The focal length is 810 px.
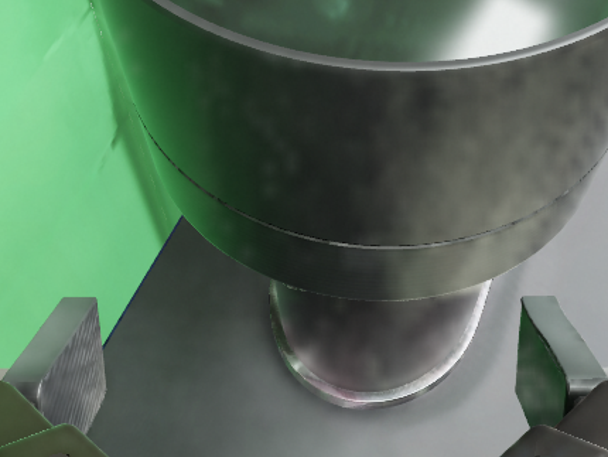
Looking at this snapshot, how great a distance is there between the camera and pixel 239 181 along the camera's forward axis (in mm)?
180

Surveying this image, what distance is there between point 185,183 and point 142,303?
0.248 metres

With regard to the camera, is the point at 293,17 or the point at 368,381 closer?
the point at 293,17

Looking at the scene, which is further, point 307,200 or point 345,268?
point 345,268

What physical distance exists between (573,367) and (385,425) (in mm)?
277

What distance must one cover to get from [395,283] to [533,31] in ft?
0.279

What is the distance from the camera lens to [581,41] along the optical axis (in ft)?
0.450

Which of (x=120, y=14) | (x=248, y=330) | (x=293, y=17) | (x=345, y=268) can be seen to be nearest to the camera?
(x=293, y=17)

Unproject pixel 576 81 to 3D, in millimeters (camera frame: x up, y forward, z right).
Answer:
(27, 147, 50)

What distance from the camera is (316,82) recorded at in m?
0.140

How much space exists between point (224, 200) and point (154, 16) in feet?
0.186

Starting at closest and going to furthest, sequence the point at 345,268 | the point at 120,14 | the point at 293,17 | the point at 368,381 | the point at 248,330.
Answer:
1. the point at 293,17
2. the point at 120,14
3. the point at 345,268
4. the point at 368,381
5. the point at 248,330

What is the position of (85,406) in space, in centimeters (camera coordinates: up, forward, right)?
(-3.4, 15.6, -4.2)

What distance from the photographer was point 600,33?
5.43 inches

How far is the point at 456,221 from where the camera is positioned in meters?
0.180

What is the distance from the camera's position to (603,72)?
150 mm

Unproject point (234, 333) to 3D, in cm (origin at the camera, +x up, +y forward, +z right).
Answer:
(-5.5, 42.9, -3.7)

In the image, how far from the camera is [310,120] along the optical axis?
15.0 centimetres

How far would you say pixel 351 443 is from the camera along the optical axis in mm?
398

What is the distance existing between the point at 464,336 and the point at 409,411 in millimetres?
47

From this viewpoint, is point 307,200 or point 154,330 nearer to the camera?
point 307,200

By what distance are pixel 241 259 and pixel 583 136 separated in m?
0.094

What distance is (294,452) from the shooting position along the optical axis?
397 millimetres
